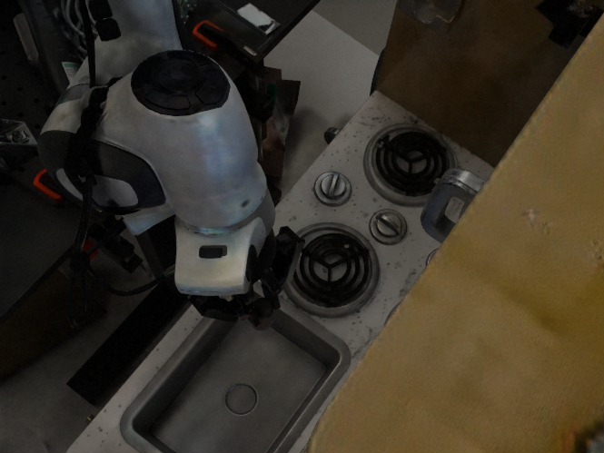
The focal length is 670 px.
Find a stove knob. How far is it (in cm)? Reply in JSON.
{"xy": [335, 185], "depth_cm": 93.3}
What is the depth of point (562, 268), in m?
0.48
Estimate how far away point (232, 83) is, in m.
0.51
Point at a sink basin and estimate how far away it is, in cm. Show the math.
Position in the image: (279, 390)
Edge pixels: (175, 351), (297, 438)
Apparent size = sqrt((297 - 175)^2 + (438 - 351)^2) = 150 px
Actual size ≈ 18.7 cm
Depth = focal length * actual size / apparent size = 670 * 18.7 / 150 = 83.5 cm
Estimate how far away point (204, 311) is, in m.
0.69
